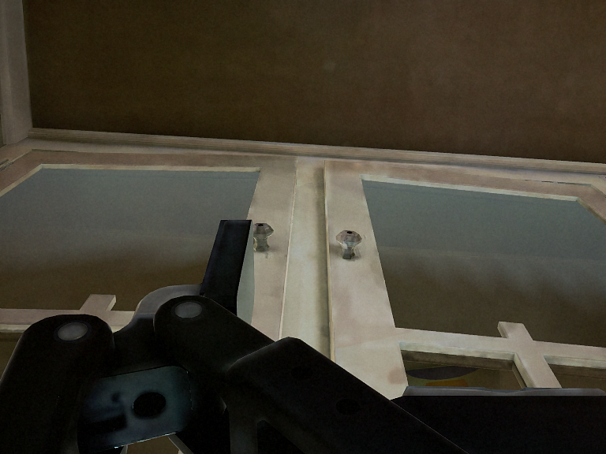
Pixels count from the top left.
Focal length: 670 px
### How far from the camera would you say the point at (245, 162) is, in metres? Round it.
1.13 metres

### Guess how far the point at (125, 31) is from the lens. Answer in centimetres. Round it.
122 centimetres

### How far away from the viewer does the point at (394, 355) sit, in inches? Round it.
23 inches

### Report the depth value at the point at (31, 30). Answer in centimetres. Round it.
122 centimetres

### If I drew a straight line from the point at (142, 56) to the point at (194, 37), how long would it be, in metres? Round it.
0.10 metres

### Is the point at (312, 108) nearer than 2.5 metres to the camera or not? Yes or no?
Yes

